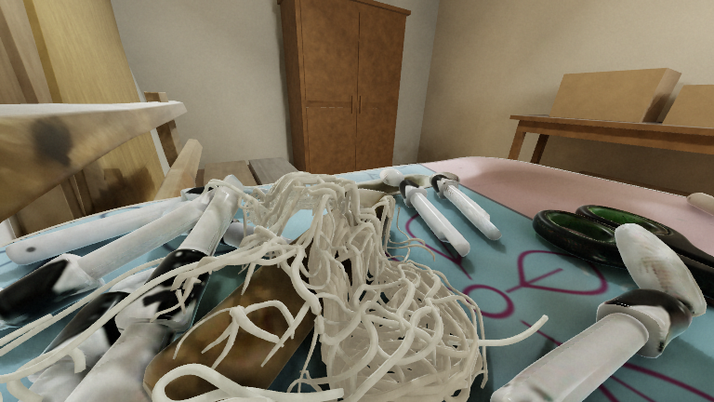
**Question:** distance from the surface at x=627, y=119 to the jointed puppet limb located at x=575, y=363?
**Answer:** Around 195.5 centimetres, point to point.

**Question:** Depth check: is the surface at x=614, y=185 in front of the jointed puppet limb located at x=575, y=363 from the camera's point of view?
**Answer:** no

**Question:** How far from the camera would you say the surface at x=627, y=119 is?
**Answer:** Maybe 125.3 centimetres.

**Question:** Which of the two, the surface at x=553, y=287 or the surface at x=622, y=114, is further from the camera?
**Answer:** The surface at x=622, y=114, I'd say.

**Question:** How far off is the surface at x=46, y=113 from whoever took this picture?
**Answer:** Roughly 18.3 centimetres from the viewpoint.

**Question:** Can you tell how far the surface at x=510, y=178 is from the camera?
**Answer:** 19.9 centimetres or so.

